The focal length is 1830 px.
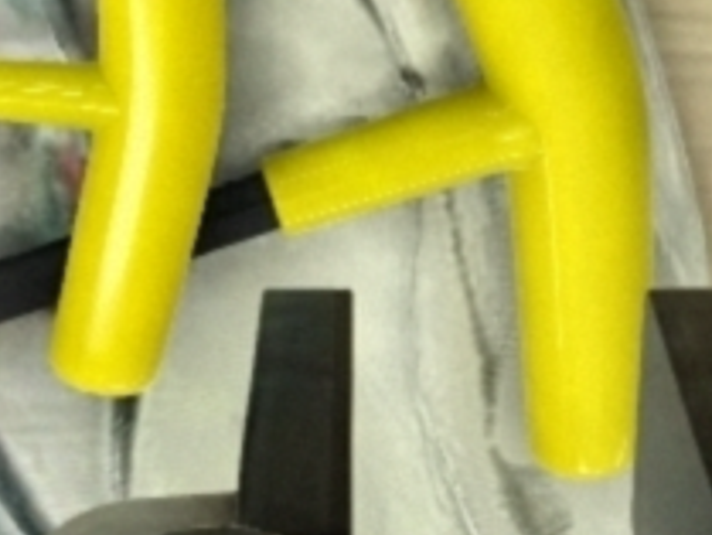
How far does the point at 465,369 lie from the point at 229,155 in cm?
5.5

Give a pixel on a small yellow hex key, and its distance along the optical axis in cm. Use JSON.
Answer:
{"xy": [161, 161], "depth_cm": 22.4}

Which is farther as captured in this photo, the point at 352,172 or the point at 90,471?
the point at 90,471

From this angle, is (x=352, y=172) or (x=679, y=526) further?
(x=352, y=172)

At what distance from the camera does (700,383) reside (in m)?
0.12

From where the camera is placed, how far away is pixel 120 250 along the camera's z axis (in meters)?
0.23

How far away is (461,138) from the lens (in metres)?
0.24

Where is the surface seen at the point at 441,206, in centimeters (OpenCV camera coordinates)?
(1.2, -0.9, 25.9)

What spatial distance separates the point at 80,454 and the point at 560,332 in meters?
0.07

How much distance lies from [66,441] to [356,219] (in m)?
0.05

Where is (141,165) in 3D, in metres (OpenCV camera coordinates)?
(-0.026, -0.013, 0.224)

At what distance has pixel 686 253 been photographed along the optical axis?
27.6cm

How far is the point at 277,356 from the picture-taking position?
0.409ft

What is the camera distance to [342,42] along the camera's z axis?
23.9 cm

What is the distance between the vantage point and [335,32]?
238mm

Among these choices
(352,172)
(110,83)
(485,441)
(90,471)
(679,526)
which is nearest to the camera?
(679,526)

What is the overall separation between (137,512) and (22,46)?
0.14 meters

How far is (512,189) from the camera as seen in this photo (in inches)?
9.99
